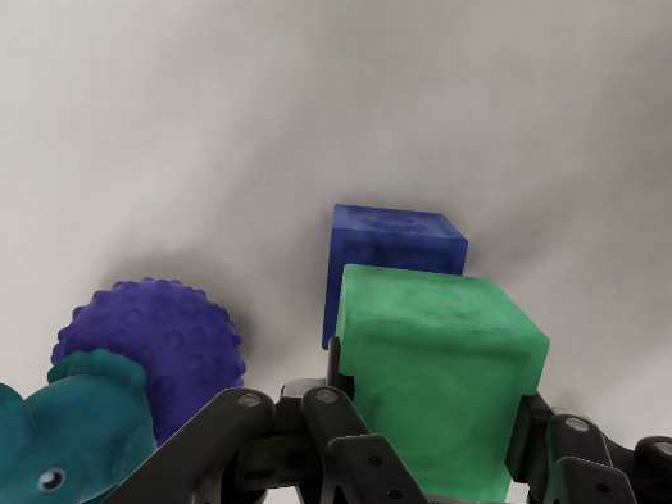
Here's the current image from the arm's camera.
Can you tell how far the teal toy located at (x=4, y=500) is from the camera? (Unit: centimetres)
I'd estimate 13 cm.
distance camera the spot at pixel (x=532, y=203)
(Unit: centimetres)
It's about 25 cm away.
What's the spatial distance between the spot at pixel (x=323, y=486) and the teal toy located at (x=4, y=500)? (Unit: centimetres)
Close to 9 cm.
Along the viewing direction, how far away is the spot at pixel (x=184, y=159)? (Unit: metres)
Somewhere near 0.25 m.
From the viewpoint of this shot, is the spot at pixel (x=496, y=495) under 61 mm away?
No.
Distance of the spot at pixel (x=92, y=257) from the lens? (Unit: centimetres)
26 cm, roughly.
